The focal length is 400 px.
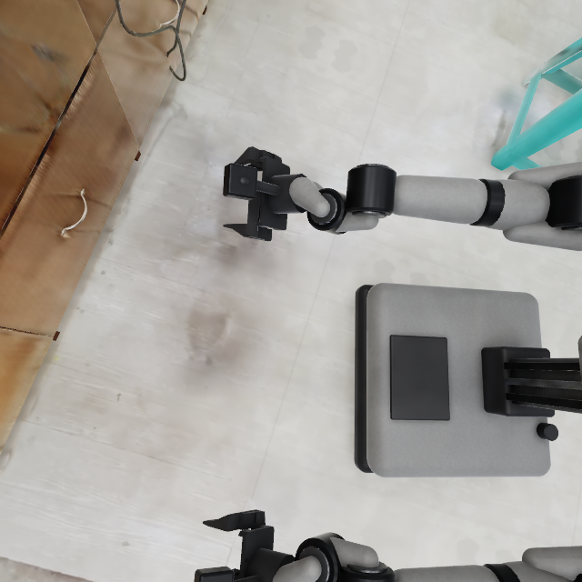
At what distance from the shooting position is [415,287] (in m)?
1.027

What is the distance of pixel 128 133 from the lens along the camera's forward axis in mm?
995

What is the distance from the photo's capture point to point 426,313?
100.9 cm

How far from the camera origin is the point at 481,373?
3.294 ft

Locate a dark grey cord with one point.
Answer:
(176,37)

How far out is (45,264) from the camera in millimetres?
825

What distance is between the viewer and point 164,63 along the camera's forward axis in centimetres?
105.5

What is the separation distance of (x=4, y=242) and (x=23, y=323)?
21.7 centimetres

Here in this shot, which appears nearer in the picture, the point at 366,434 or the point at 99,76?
the point at 99,76

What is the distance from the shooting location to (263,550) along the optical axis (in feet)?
1.740

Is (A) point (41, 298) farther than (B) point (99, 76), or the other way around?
(A) point (41, 298)

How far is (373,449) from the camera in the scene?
0.952 m

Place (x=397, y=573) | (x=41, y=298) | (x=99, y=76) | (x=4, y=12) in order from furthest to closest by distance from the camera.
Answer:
(x=41, y=298) → (x=99, y=76) → (x=4, y=12) → (x=397, y=573)

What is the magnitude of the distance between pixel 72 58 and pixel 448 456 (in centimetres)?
111.8

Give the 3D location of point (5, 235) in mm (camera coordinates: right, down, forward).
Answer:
(-478, -92, 675)

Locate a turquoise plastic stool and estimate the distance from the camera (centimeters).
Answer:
(550, 134), 115.4 centimeters

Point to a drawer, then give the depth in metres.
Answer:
(47, 262), 0.833 metres

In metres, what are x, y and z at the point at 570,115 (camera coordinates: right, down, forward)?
(0.754, -0.475, 1.085)

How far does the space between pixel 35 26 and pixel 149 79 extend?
0.449 m

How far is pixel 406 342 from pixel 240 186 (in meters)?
0.626
